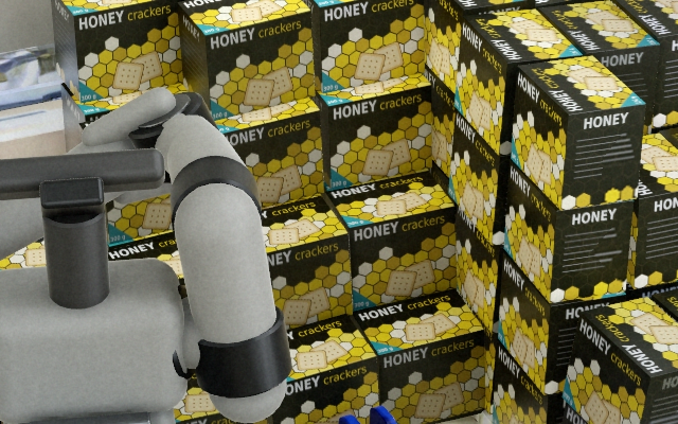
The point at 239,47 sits 3.09 metres from the camera.
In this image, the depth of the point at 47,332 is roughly 2.38 metres.
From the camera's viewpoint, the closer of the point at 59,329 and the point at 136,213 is the point at 59,329.
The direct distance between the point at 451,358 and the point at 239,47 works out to 0.48 metres.
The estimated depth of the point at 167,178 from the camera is 2.60 metres.
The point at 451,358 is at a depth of 3.14 metres.
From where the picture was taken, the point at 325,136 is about 3.19 metres away.
